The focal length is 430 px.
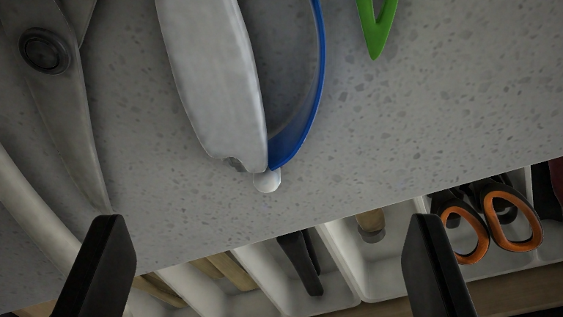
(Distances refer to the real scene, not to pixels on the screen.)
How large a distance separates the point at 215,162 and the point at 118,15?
81 millimetres

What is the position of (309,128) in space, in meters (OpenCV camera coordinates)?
(0.011, -0.012, 0.171)

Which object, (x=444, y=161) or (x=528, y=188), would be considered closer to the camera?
(x=444, y=161)

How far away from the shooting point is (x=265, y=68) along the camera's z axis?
18.1 cm

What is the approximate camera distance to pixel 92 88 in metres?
0.187

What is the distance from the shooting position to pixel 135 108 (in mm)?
194

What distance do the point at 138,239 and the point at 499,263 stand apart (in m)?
0.392

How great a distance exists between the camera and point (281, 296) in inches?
20.46

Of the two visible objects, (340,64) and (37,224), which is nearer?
(340,64)

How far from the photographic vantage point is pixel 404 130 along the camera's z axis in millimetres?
203

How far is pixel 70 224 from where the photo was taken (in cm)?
24.5

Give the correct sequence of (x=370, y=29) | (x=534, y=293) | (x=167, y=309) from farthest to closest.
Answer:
(x=167, y=309) > (x=534, y=293) > (x=370, y=29)

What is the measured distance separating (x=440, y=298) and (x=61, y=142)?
0.574 feet

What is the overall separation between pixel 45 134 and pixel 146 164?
47 millimetres

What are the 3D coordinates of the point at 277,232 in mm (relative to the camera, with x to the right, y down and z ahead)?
(-2, 43, 250)

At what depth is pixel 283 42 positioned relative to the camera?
17.3 centimetres

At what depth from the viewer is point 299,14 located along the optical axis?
0.544 feet
